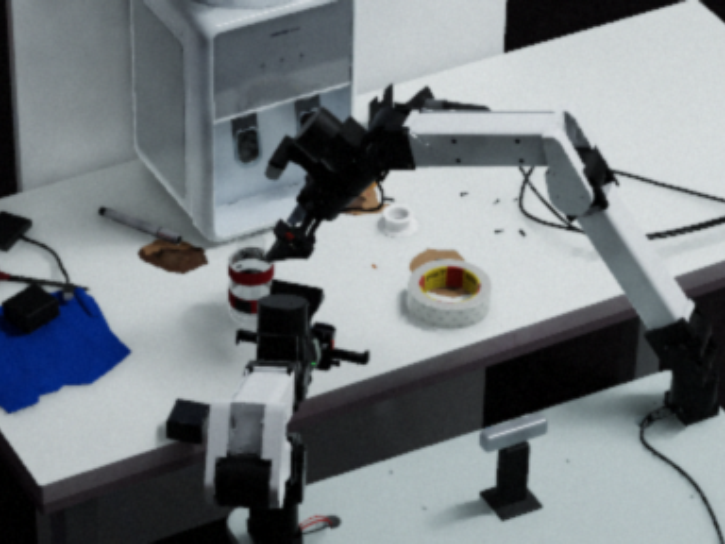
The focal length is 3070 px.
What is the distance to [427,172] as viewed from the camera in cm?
446.4

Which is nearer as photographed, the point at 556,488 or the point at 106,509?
the point at 556,488

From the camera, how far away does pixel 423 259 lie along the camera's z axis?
14.092ft

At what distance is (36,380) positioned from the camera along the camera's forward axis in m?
4.043

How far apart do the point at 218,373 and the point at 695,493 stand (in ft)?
2.164

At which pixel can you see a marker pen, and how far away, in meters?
(165, 237), 4.304 meters

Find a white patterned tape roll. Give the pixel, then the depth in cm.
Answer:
(420, 278), 420.1 cm

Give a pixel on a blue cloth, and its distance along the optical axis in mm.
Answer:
(16, 363), 4076 mm

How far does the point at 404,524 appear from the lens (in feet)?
12.599

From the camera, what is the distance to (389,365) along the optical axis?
410.3 cm

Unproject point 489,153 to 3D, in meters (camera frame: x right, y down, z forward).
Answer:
(0.161, -0.149, 3.865)

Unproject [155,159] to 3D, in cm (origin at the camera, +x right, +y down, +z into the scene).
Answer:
(-29.5, -16.0, 437.6)

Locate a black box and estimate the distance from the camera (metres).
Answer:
(195, 422), 3.951 metres

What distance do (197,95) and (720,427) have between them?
0.836 meters

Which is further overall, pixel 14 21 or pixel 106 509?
pixel 106 509

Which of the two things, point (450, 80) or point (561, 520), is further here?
point (450, 80)

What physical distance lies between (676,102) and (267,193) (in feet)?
2.214

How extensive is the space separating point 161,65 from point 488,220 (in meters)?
0.518

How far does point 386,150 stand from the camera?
3.905 m

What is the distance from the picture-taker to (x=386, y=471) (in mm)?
3921

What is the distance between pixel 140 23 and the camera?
4.279m
